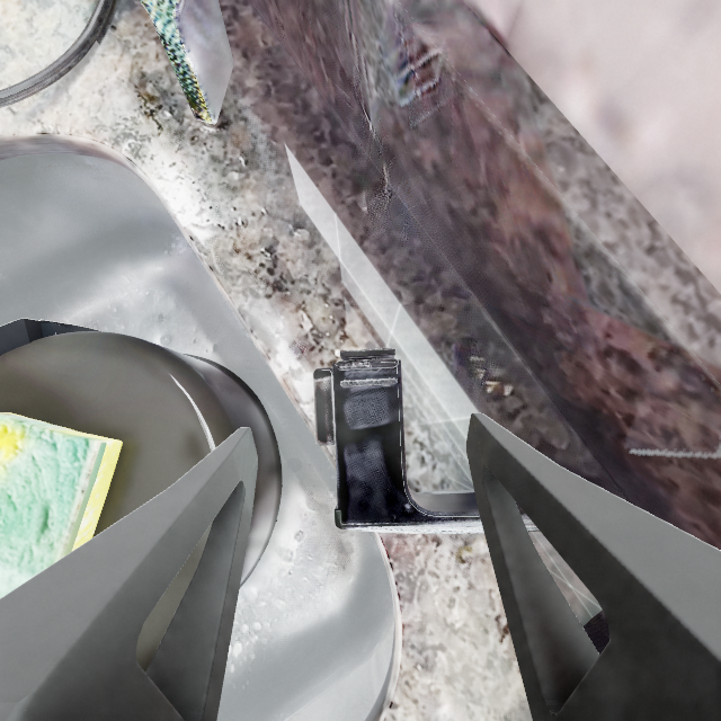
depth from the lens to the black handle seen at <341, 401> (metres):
0.154
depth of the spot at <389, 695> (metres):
0.176
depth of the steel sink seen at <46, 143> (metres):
0.230
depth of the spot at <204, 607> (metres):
0.089
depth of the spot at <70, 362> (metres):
0.247
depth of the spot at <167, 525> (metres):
0.067
